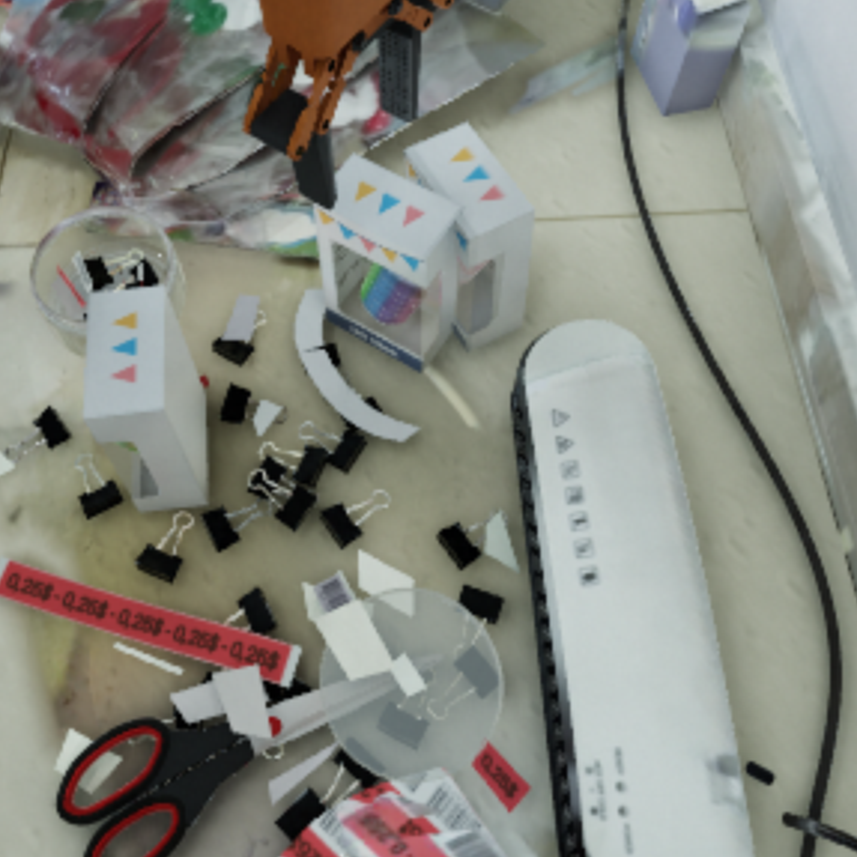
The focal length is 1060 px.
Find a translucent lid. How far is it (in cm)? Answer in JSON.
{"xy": [461, 694], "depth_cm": 59.2}
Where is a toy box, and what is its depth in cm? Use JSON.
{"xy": [374, 213], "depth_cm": 62.2}
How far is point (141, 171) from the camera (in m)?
0.800
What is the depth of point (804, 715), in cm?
58.4
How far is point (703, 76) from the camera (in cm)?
79.4
